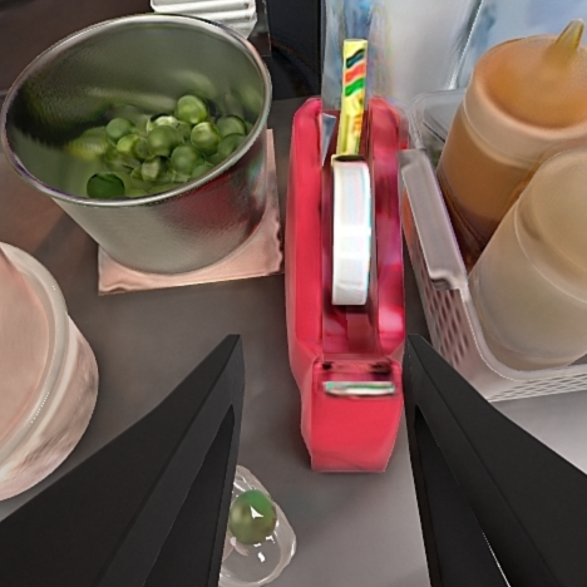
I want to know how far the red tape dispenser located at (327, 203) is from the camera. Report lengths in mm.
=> around 334 mm
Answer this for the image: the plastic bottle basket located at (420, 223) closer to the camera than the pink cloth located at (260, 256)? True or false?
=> true
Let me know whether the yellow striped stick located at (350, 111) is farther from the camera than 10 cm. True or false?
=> true
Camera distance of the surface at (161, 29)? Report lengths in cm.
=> around 31.8 cm
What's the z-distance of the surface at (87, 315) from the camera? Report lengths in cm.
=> around 34.4 cm
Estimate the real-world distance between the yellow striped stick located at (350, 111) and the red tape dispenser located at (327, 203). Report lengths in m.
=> around 0.070 m
